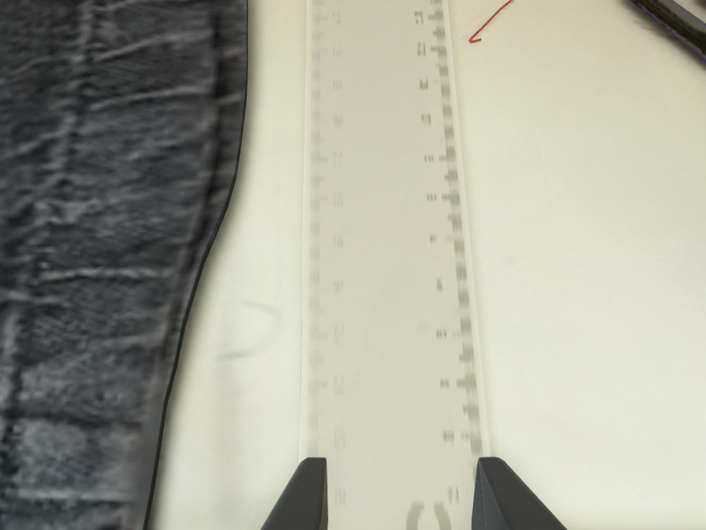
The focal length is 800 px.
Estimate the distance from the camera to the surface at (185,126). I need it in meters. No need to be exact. 0.17
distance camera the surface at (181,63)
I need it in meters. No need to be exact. 0.18
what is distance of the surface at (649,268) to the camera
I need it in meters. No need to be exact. 0.16
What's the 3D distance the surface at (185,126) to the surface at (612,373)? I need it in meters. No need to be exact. 0.10
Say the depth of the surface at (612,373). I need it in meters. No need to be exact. 0.15
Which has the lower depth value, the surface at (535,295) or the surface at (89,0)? surface at (535,295)
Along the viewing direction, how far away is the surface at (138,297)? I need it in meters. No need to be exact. 0.15
